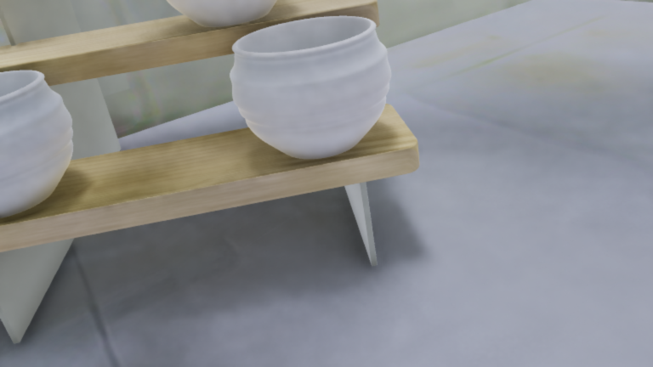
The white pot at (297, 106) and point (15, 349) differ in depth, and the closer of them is the white pot at (297, 106).
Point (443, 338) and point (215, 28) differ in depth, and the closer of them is point (443, 338).
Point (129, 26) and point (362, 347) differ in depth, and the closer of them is point (362, 347).
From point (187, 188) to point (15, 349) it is 9.9 centimetres.
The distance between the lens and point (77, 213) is 20.9 centimetres.
